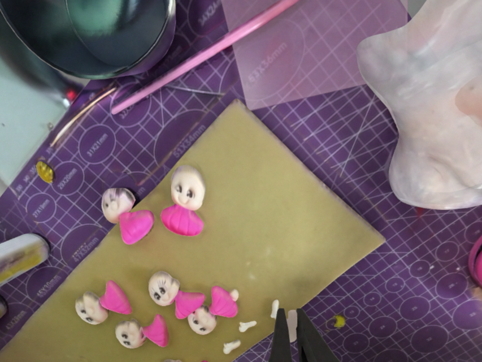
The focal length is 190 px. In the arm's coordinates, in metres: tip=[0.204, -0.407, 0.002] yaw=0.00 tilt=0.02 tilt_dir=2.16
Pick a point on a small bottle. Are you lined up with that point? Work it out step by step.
Small bottle: pixel (1, 260)
Spot straight below the gripper: (282, 266)
Error right in the image ≈ -0.182 m
Error up in the image ≈ 0.016 m
Image right, in the arm's axes = (cos(yaw), sin(yaw)) = (cos(0.00), sin(0.00)) = (1.000, 0.000)
Image up, in the arm's axes = (-sin(yaw), cos(yaw)) = (0.000, 1.000)
Move = error right × image right + error up × image up = -0.182 × (1.000, 0.000) + 0.016 × (0.000, 1.000) = (-0.182, 0.016) m
Target = tip + move = (0.204, -0.407) + (-0.182, 0.016) = (0.022, -0.391) m
Length of the move = √((-0.182)² + 0.016²) = 0.183 m
Lined up (within 0.02 m)? 0.183 ≥ 0.02, so no
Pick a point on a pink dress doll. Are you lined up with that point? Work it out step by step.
Pink dress doll: pixel (137, 227)
Spot straight below the gripper: (282, 266)
Error right in the image ≈ -0.099 m
Error up in the image ≈ 0.034 m
Image right, in the arm's axes = (cos(yaw), sin(yaw)) = (cos(0.00), sin(0.00)) = (1.000, 0.000)
Image up, in the arm's axes = (-sin(yaw), cos(yaw)) = (0.000, 1.000)
Move = error right × image right + error up × image up = -0.099 × (1.000, 0.000) + 0.034 × (0.000, 1.000) = (-0.099, 0.034) m
Target = tip + move = (0.204, -0.407) + (-0.099, 0.034) = (0.105, -0.373) m
Length of the move = √((-0.099)² + 0.034²) = 0.105 m
Lined up (within 0.02 m)? 0.105 ≥ 0.02, so no
